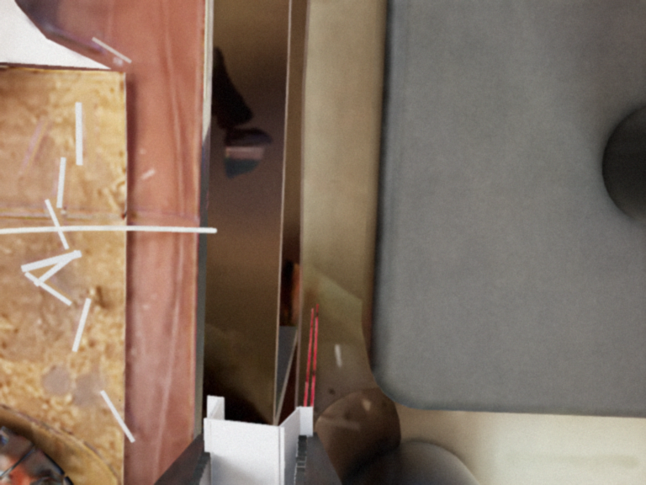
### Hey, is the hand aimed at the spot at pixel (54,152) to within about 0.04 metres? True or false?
false

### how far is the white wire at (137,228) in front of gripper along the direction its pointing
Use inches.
about 6.1 inches

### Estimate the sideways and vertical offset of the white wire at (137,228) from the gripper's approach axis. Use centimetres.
left 5.5 centimetres and down 2.6 centimetres

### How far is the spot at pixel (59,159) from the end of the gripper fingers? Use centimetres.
about 18.3 centimetres

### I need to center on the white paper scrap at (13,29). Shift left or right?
left

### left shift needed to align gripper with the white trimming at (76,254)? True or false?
true

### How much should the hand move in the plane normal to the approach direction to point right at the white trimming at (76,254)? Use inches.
left 3.0 inches and down 1.4 inches

